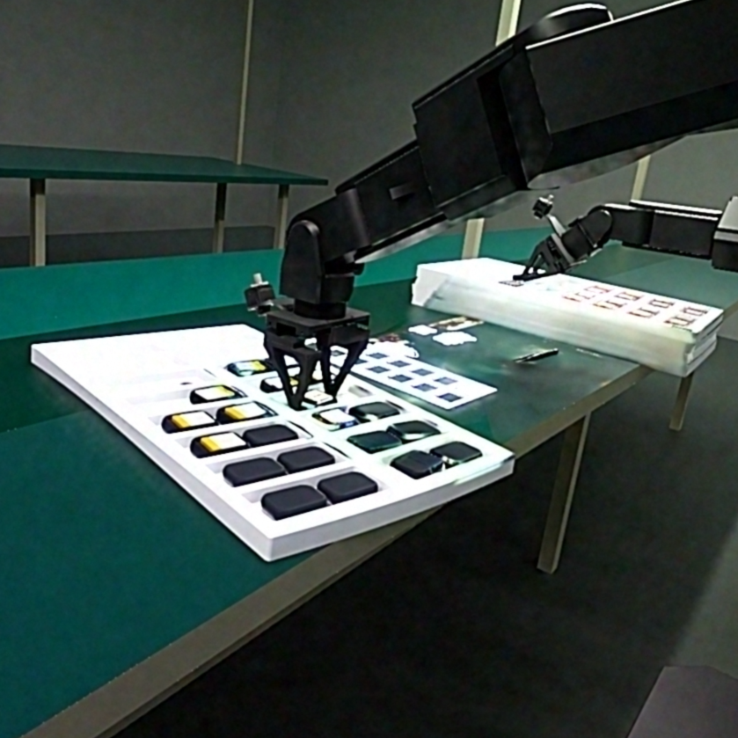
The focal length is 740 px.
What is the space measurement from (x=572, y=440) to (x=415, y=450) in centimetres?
121.2

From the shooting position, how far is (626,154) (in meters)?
0.526

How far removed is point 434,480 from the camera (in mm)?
664

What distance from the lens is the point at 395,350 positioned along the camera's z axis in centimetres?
109.0

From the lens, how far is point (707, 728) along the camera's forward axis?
3.672 feet

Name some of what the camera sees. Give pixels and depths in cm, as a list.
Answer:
- white sheet (472,393): 95.3 cm

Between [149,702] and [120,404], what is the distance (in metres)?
0.609

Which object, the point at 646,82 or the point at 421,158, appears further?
the point at 421,158

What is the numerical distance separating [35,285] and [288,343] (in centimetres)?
63.6

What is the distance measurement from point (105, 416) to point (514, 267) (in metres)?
1.001

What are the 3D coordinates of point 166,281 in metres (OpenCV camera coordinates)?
(-0.361, -0.156, 1.334)

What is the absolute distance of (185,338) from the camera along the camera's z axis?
0.977 meters

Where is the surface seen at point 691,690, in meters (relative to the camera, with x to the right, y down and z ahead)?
(0.522, 0.519, 1.197)

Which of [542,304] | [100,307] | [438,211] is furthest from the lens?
[542,304]

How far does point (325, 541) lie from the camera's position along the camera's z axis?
22.90 inches

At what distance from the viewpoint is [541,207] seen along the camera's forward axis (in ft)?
4.370

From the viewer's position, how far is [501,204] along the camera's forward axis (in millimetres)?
601

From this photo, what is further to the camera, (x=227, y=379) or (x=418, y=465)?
(x=227, y=379)
